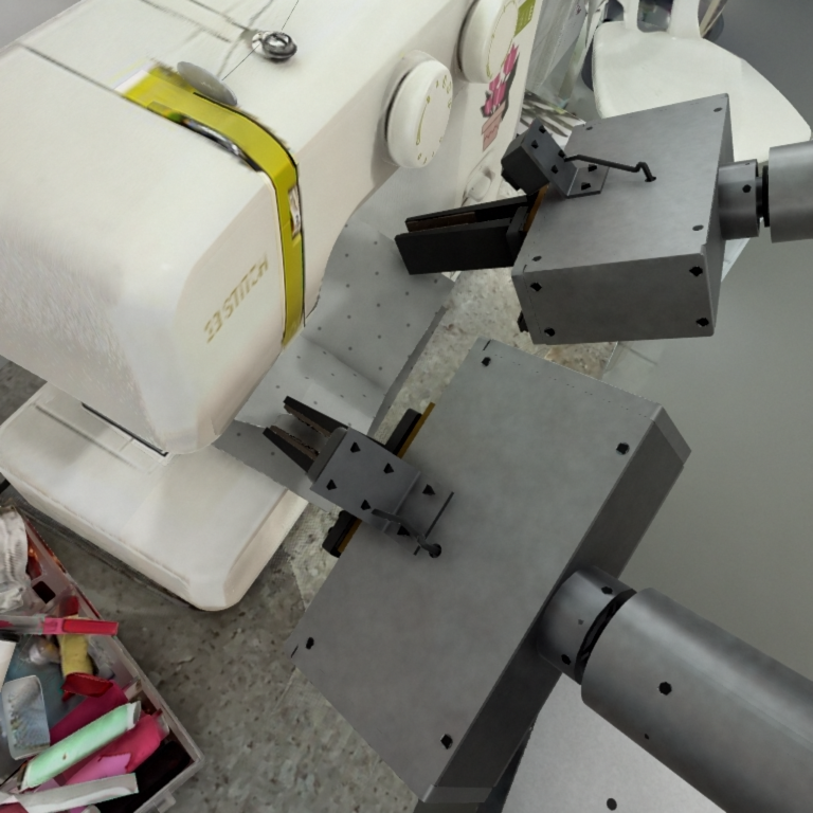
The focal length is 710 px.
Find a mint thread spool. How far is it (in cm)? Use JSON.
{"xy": [129, 712], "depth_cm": 35.0}
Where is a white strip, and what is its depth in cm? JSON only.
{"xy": [123, 788], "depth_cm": 34.4}
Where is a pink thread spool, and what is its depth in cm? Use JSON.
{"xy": [108, 761], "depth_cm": 34.6}
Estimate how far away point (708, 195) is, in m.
0.313
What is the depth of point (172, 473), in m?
0.395
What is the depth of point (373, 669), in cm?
25.2
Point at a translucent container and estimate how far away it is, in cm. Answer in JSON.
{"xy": [20, 715], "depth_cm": 34.6}
